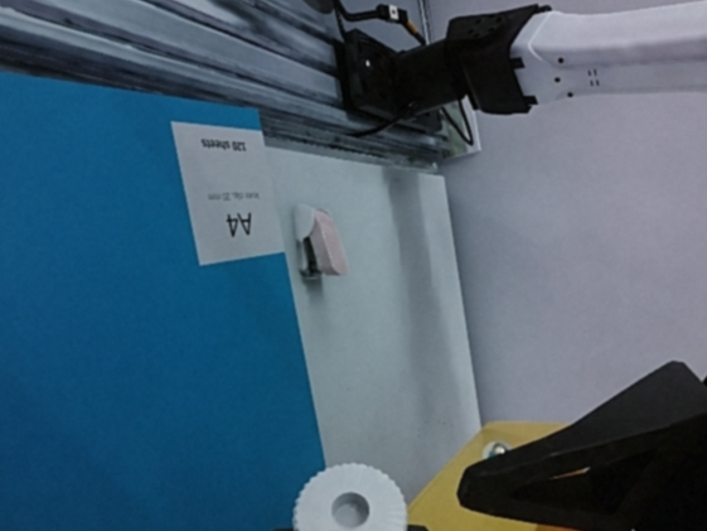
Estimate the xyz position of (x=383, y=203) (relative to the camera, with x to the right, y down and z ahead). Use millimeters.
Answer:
(33, -67, 557)

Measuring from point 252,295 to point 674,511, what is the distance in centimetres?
23.5

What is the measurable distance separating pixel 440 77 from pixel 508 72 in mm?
77

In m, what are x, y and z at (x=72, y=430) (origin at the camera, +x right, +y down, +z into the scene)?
(-0.124, 0.073, 0.226)

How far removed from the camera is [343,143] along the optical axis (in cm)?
51.4

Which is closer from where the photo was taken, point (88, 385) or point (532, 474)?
point (532, 474)

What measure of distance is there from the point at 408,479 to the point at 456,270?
0.30 meters

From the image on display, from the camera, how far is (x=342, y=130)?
51.8 centimetres

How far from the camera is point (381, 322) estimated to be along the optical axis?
0.52 m

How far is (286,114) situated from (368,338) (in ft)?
0.72

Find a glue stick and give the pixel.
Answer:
(359,529)

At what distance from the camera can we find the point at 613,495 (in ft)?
0.56

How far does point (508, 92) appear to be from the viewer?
469mm

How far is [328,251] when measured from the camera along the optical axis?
400 mm

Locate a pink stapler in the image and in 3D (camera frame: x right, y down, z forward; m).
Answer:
(320, 245), at (-0.026, -0.016, 0.403)

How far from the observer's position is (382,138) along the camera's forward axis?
600 mm

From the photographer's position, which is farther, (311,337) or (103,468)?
(311,337)

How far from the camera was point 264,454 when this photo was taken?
12.11 inches

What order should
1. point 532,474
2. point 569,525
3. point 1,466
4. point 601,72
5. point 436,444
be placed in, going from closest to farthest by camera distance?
point 532,474, point 569,525, point 1,466, point 601,72, point 436,444
